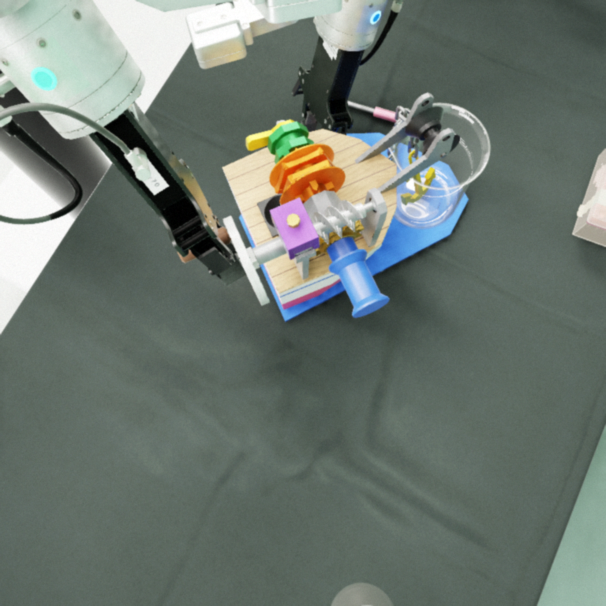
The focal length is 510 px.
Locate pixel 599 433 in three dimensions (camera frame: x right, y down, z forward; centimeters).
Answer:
(31.1, 13.7, 53.4)

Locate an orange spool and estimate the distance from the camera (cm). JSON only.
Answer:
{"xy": [308, 171], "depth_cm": 41.4}

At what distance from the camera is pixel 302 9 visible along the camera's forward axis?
26.4 cm

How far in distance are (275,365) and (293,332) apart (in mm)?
42

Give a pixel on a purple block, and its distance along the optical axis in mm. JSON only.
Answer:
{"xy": [297, 239], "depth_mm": 359}

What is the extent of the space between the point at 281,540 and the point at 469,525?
0.632ft

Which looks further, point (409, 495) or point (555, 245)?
point (555, 245)

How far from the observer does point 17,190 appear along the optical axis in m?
1.183

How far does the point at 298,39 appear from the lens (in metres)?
0.674

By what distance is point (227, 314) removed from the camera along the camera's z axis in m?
0.586

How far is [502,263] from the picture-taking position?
23.00 inches

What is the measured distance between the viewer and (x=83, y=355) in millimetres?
583

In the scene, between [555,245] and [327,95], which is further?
[555,245]

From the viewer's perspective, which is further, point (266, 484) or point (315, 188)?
point (266, 484)

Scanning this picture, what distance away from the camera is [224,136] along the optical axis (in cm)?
64.3

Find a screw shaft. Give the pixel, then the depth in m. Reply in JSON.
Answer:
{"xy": [339, 215], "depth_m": 0.382}

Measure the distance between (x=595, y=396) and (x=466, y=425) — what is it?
14.1 cm

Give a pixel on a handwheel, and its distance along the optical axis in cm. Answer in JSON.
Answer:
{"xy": [248, 266], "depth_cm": 35.4}

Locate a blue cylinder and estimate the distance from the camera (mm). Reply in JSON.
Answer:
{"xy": [358, 271], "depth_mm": 401}

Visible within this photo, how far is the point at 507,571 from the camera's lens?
1.661ft

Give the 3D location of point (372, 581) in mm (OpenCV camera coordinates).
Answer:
(70, 279, 510)

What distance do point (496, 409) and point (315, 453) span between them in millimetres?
200
